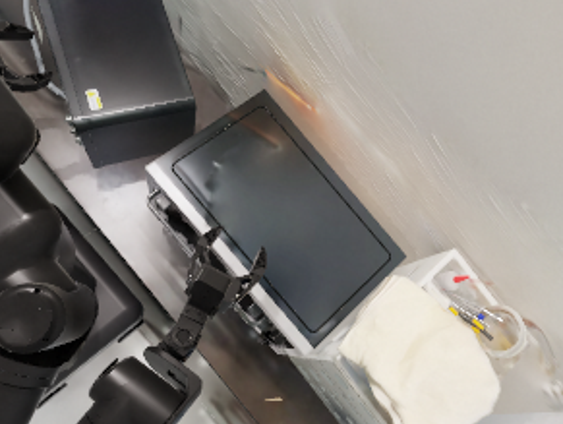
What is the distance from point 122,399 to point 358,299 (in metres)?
0.54

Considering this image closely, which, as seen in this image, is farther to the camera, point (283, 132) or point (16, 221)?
point (283, 132)

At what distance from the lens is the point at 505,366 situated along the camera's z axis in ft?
3.20

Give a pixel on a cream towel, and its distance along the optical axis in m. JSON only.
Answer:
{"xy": [426, 361], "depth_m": 0.879}

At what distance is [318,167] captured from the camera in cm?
114.8

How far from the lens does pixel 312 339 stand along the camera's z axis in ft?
3.44

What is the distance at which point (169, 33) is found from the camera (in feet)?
4.04

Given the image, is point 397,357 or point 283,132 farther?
point 283,132

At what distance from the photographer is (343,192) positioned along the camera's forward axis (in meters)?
1.15

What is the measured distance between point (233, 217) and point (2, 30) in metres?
0.58

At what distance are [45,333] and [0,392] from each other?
3.35 inches

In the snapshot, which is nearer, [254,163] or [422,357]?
[422,357]

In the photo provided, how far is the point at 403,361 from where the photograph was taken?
2.907ft

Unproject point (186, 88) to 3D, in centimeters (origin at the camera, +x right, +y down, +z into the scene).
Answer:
(-21.9, -29.4, 120.6)

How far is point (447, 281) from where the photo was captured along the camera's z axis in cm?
98.9

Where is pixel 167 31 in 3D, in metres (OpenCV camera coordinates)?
(-0.270, -0.436, 1.232)

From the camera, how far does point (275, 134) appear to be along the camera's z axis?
114.8 centimetres

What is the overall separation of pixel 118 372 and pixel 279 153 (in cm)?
58.0
